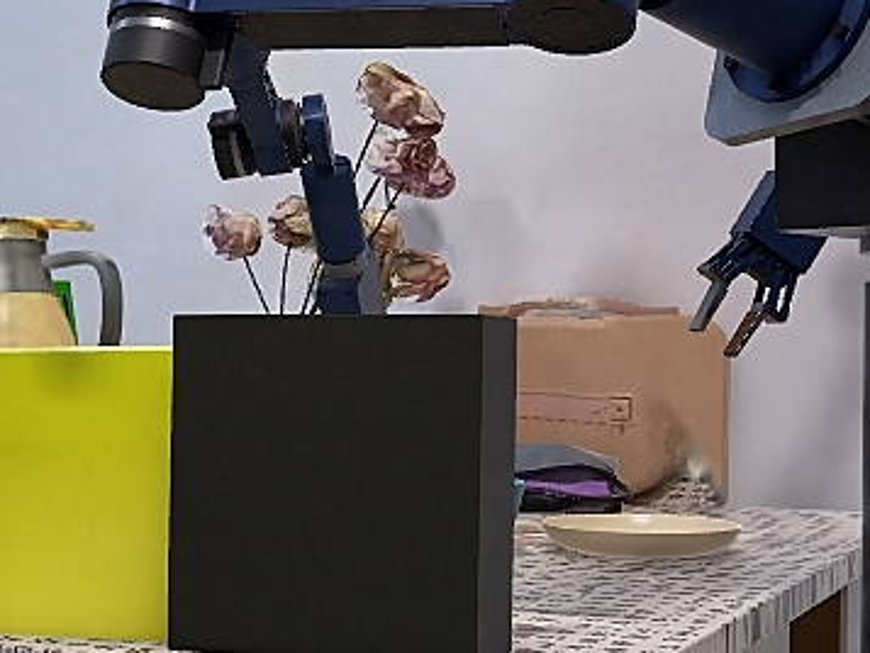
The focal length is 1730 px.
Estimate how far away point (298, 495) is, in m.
1.090
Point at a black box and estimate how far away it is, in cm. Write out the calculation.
Pixel: (315, 551)
Endpoints: (170, 488), (513, 495)
Apparent span = sqrt((513 - 170)^2 + (495 - 488)^2) = 343 px
Physical span: about 22.1 cm
Depth = focal length * physical span / apparent span = 1730 * 22.1 / 343 = 111.5 cm
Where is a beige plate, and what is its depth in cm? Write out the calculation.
Pixel: (668, 542)
Endpoints: (548, 536), (735, 536)
Apparent span = 735 - 548 = 187 px
Physical span: about 17.5 cm
Depth = focal length * physical span / apparent span = 1730 * 17.5 / 187 = 161.9 cm
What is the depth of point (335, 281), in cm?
161.7
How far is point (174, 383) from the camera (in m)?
1.125
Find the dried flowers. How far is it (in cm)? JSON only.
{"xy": [383, 91], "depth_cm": 210.4}
